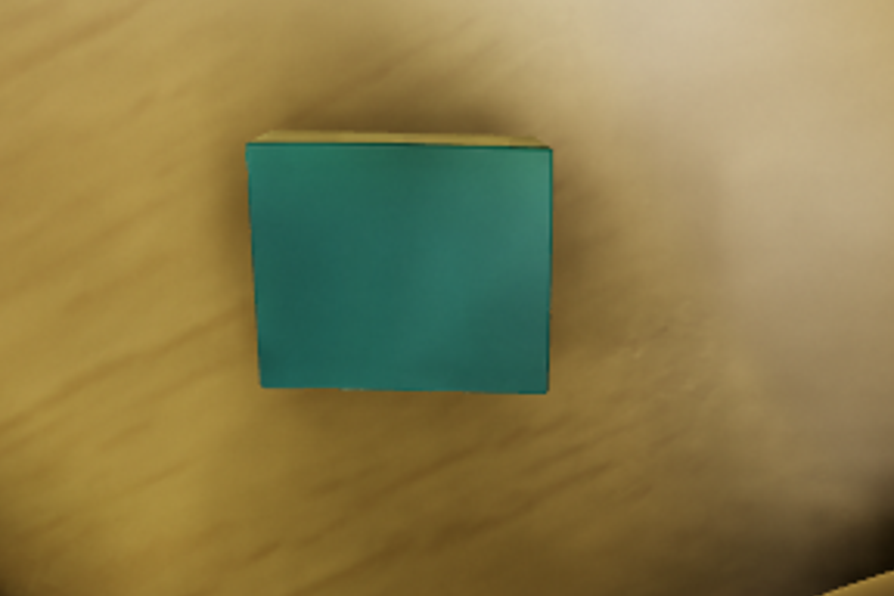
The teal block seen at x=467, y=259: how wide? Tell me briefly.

Somewhere near 32 mm.

